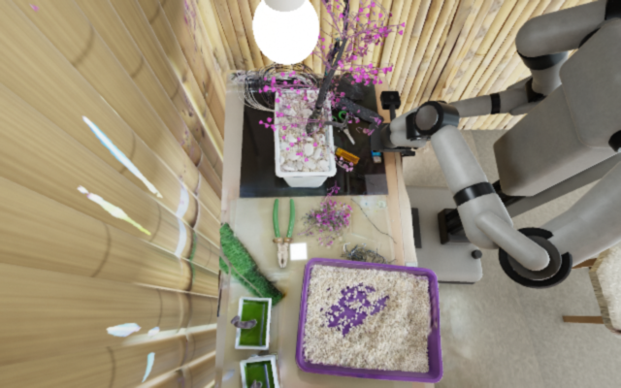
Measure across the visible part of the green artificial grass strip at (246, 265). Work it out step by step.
Physical span ≈ 23.6 cm
Edges: (219, 229), (275, 303)
Span in the image = √((275 − 219)² + (303 − 229)²) = 93 px
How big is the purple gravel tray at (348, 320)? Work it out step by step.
Physical span ≈ 32.1 cm
Edges: (298, 313), (440, 327)
Span in the image = √((440 − 298)² + (327 − 313)²) = 143 px
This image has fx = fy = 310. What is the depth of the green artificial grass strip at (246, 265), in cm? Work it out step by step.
Distance from the camera = focal length × physical span / span in the image = 310 × 23.6 / 93 = 78.7 cm
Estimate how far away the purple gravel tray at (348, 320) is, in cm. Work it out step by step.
Distance from the camera = focal length × physical span / span in the image = 310 × 32.1 / 143 = 69.6 cm
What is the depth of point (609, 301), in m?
1.160
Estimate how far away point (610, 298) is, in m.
1.163
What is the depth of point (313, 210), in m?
0.822
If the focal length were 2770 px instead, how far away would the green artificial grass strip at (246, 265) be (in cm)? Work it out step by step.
Distance from the camera = focal length × physical span / span in the image = 2770 × 23.6 / 93 = 702.9 cm
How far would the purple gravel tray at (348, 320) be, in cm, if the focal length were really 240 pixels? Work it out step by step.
Distance from the camera = focal length × physical span / span in the image = 240 × 32.1 / 143 = 53.9 cm
